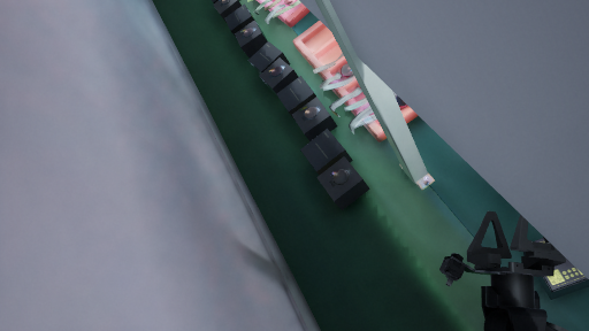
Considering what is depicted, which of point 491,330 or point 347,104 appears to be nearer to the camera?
point 491,330

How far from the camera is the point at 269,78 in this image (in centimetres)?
137.1

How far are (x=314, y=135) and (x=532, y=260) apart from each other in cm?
70.6

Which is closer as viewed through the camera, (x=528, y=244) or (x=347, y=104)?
(x=528, y=244)

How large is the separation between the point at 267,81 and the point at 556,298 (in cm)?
96.1

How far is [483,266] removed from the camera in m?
0.65

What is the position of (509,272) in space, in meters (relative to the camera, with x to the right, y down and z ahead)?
(0.305, 0.153, 0.610)

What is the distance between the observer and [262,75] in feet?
4.57

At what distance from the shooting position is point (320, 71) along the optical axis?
1325mm

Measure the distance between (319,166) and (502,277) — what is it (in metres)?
0.58

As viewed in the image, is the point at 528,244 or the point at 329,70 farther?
the point at 329,70

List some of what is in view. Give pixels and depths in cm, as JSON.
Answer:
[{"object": "white post", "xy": [385, 102], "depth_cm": 79.9}, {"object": "black box", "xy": [243, 18], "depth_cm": 158.8}, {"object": "grey strap watch", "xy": [338, 102], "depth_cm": 122.8}, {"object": "red tray", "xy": [292, 16], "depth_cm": 151.6}]

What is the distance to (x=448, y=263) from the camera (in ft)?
2.02

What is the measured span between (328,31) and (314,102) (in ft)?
1.08

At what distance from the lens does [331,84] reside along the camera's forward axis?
1270mm

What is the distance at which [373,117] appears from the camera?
116.0 cm

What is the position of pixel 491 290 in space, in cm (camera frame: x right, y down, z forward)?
(28.4, 18.0, 61.8)

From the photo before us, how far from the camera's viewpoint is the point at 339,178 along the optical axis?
1.07m
